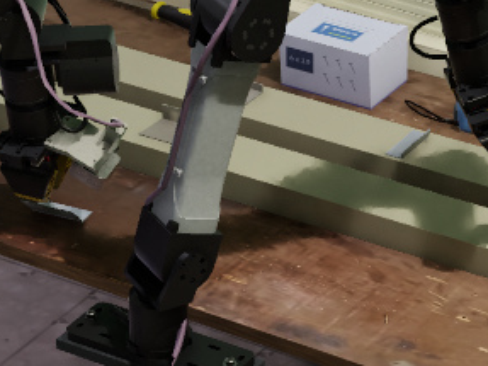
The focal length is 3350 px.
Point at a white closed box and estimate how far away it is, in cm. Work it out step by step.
Pixel: (344, 40)
Opposite edges: (333, 100), (355, 13)
Apparent size = √((355 - 333)² + (100 - 13)²) = 90 px
Physical size ≈ 11.1 cm
Distance from the camera = focal length · physical size / apparent size = 3350 · 11.1 / 90 = 413.2 cm
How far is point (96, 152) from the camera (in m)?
3.646
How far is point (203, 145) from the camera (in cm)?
340.2
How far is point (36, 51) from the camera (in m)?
3.519
